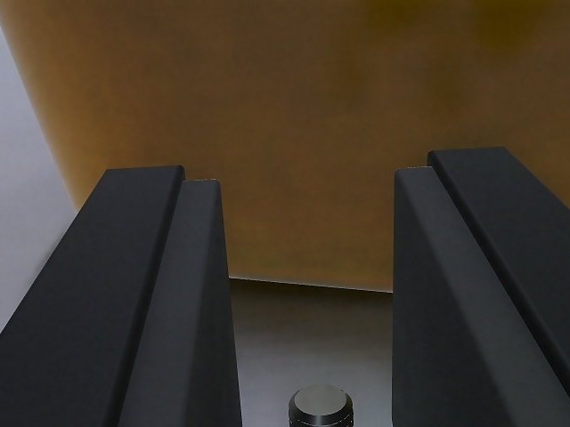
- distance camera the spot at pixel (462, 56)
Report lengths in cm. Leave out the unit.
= 10.5
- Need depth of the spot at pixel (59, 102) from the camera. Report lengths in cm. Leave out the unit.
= 13.4
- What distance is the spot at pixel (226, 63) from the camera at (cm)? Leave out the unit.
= 11.5
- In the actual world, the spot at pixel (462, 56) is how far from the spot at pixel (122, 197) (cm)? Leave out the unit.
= 6.5
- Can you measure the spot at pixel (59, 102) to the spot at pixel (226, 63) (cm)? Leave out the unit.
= 3.7
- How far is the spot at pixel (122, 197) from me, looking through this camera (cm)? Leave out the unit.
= 5.6
